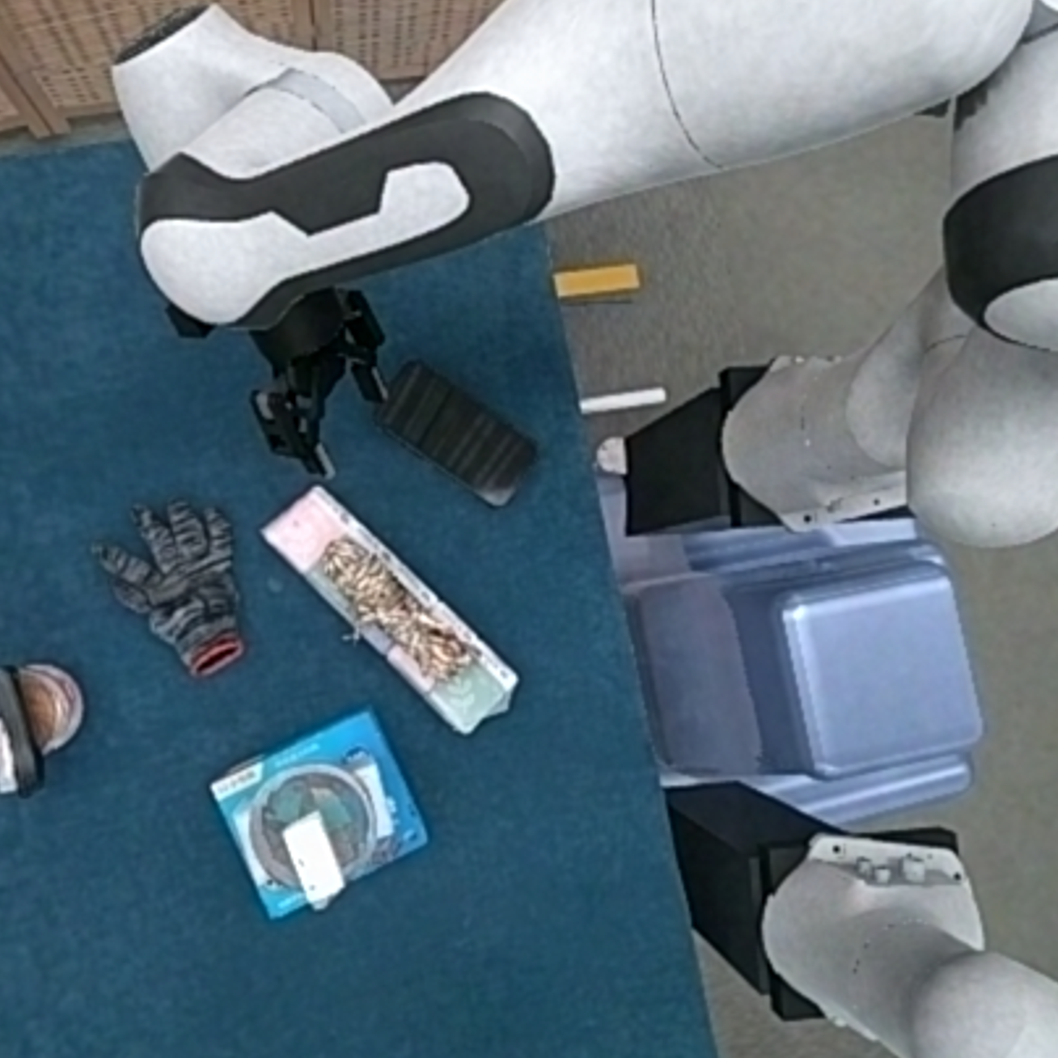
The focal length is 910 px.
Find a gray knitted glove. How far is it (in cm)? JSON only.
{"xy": [205, 619], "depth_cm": 89.7}
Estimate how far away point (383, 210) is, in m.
0.41
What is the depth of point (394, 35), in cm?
157.1
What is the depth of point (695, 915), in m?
1.12
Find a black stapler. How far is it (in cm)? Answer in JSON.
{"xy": [14, 724], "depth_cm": 80.8}
